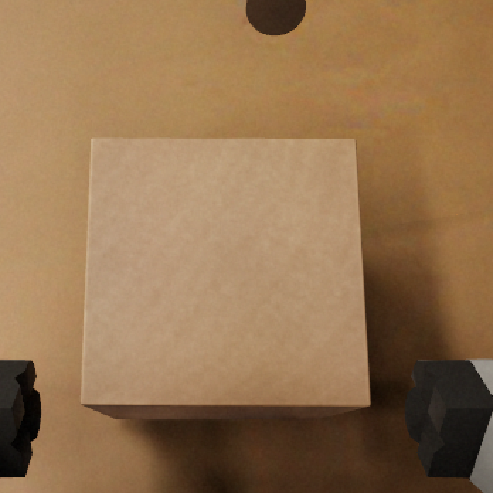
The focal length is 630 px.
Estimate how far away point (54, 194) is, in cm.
20.2
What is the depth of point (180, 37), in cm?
21.4
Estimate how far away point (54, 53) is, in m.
0.213
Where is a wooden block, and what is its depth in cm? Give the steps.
Location: (183, 247)
Edge pixels: (225, 418), (227, 138)
Size in the image = sqrt((227 - 225)^2 + (418 - 138)^2) = 280 px
Real size: about 6.2 cm
Depth = focal length * real size / size in the image = 630 * 6.2 / 280 = 13.9 cm
